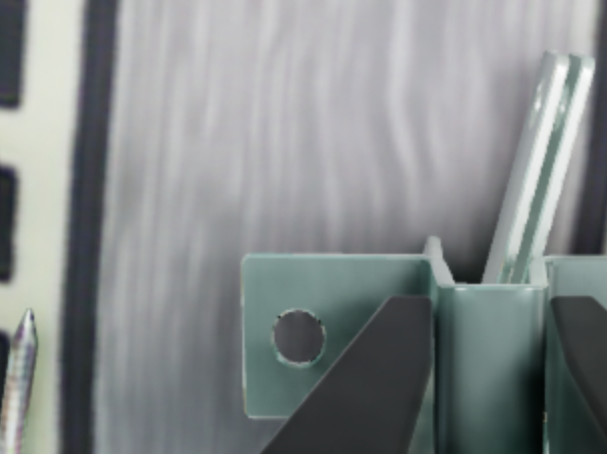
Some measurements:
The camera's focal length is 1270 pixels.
Can you tell how far the spot at x=199, y=27 is from the camera? Report lengths in cm.
Answer:
14.7 centimetres
camera distance: the spot at x=503, y=249 less than the spot at x=33, y=439?
Answer:
Yep
Checking: how far is the spot at x=11, y=123 from my camera right now? Report lengths in cm.
Answer:
15.0 centimetres
From where this photo was taken, how far away is the spot at x=7, y=351? Report lengths in cm.
Answer:
15.6 centimetres
how far away is the spot at x=83, y=109 from the spot at x=33, y=439
Report lengths in cm.
Answer:
4.1 centimetres
Roughly how far is the spot at x=7, y=115 from the spot at x=7, y=351 in the actual scene? Report lengths in cm.
Answer:
2.8 centimetres
How far is the spot at x=7, y=115 from where the picture was taken? Report lengths in cm.
Answer:
15.0 centimetres
Give me the range from the camera to the spot at x=83, y=109. Report lengths in cm.
Answer:
14.9 centimetres
